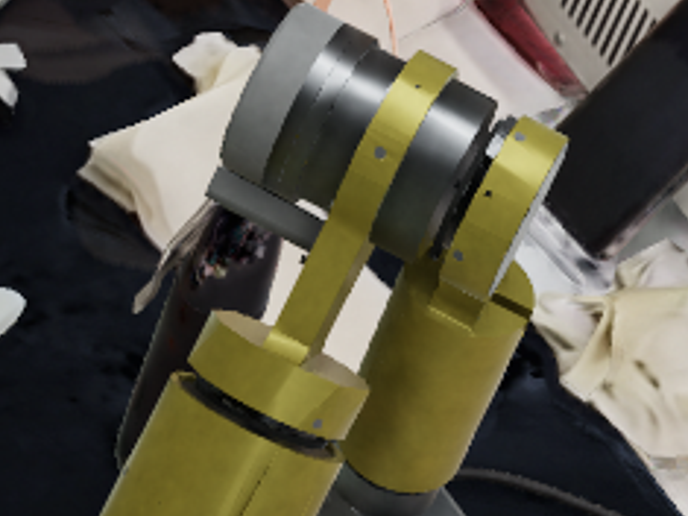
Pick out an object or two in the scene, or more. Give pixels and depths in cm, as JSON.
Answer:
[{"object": "black phone", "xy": [636, 159], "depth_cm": 167.6}]

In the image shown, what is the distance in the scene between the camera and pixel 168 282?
157.2cm

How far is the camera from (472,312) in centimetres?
106.4

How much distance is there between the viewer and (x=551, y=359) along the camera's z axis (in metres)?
1.614

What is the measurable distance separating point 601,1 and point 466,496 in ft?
1.136

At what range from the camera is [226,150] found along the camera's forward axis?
104.5cm

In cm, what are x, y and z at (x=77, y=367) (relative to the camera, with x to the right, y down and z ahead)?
(-12.8, 5.3, 151.4)

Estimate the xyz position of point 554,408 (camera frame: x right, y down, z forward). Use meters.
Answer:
(0.108, 0.077, 1.589)

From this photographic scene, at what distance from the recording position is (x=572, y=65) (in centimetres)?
177.5

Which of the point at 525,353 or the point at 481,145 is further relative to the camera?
the point at 525,353

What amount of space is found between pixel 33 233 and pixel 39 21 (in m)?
0.158

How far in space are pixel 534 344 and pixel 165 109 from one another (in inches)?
9.17

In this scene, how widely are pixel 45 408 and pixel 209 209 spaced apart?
0.270m

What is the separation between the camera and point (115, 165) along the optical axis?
5.187ft

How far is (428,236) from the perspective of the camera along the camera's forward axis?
105.5cm

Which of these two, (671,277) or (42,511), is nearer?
(42,511)

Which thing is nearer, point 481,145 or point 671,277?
point 481,145

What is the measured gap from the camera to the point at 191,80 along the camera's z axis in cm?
167.0
